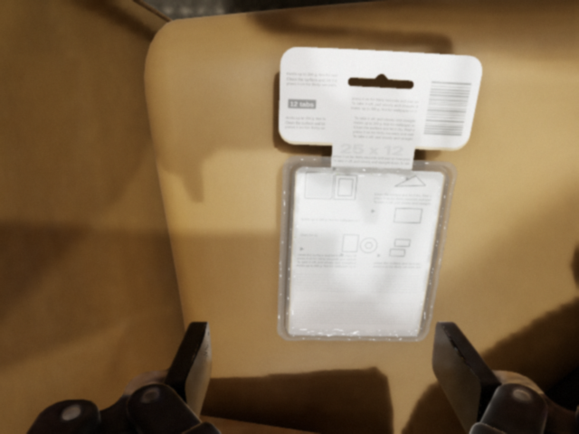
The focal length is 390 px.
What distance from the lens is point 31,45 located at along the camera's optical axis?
0.456ft

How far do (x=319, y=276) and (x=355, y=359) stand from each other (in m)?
0.085

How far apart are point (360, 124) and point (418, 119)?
1.17 inches

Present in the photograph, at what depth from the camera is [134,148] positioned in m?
0.221

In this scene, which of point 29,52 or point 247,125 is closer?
point 29,52

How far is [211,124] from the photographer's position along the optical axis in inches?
8.52

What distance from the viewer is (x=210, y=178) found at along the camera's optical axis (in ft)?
0.742

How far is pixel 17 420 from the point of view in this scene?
131mm

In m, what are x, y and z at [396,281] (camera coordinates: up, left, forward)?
(-0.038, -0.064, 0.230)

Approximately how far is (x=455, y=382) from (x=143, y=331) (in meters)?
0.176

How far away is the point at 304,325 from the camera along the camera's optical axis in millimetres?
239

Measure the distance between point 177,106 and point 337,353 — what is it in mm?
192

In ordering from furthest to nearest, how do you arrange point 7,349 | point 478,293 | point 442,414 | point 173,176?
point 442,414
point 478,293
point 173,176
point 7,349

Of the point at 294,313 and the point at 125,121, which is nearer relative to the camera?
the point at 125,121

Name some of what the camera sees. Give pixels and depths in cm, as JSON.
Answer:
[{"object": "blister pack", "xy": [365, 241], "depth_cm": 22.0}]

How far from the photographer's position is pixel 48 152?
0.485ft

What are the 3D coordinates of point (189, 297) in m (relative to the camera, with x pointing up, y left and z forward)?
(-0.053, 0.066, 0.257)

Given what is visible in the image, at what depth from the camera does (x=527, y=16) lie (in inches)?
8.51
